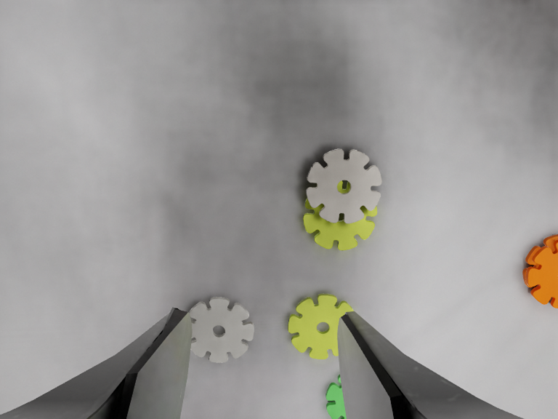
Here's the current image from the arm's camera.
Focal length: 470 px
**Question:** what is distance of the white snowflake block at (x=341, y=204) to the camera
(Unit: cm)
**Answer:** Looks like 20.0 cm.

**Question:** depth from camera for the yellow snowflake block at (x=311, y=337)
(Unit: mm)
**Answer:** I'd estimate 217 mm.

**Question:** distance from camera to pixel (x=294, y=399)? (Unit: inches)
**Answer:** It's roughly 9.0 in from the lens.

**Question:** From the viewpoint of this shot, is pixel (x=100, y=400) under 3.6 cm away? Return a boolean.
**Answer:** false

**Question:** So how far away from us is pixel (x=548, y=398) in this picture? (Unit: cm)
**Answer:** 22.9 cm or so.

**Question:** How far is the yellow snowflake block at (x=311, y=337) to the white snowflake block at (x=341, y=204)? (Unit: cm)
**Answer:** Straight line: 6.4 cm.

